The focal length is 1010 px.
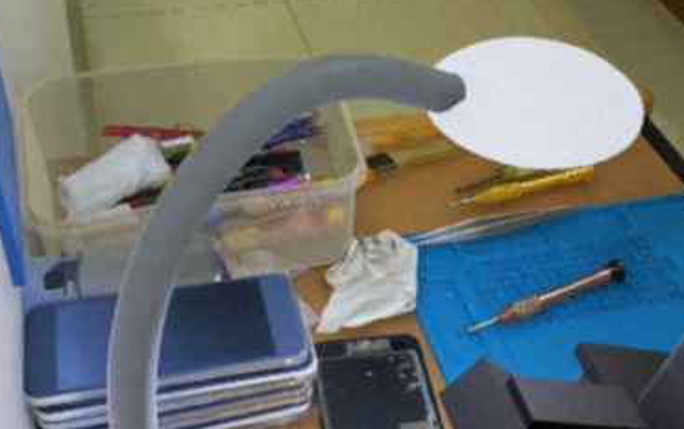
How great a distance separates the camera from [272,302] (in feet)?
1.770

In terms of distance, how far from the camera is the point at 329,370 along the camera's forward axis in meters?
0.568

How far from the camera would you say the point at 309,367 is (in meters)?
0.515

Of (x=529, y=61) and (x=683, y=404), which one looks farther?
(x=683, y=404)

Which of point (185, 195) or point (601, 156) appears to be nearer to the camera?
point (185, 195)

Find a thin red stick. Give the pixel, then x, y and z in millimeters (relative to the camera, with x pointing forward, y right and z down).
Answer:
(108, 132), at (678, -152, -54)

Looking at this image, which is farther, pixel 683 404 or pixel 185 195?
pixel 683 404

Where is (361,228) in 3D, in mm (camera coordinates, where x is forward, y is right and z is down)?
(674, 13, 9)

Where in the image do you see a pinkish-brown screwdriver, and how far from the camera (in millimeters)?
[555, 294], 606 millimeters

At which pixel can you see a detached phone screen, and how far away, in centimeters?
(372, 385), 55.9 centimeters

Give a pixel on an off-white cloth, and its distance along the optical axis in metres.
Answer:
(376, 276), 0.622 metres

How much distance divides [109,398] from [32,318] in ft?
0.941

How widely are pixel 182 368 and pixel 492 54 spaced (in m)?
0.267

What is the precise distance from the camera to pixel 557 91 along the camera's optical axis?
0.921ft

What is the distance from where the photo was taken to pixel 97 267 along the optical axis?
0.562 m

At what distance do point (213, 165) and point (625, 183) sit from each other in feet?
1.745

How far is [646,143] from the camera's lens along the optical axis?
2.489 ft

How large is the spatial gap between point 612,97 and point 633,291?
36.7 cm

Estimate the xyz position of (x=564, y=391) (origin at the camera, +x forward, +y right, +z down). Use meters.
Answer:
(0.340, 0.076, 0.060)

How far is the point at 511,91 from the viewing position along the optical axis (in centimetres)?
28.1

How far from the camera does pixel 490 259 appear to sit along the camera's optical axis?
25.45 inches
